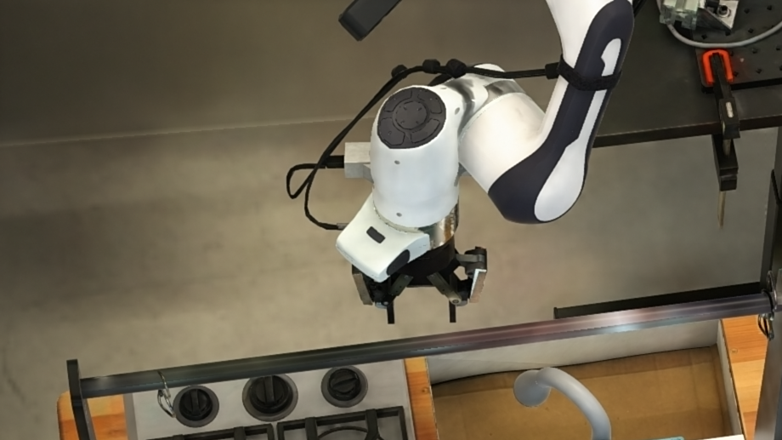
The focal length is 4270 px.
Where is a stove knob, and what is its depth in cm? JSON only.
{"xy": [277, 395], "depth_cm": 455.0}
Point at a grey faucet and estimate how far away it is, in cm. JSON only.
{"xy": [536, 382], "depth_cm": 438.8}
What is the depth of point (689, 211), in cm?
533.7
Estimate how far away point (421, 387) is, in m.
4.588
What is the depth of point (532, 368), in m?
4.685
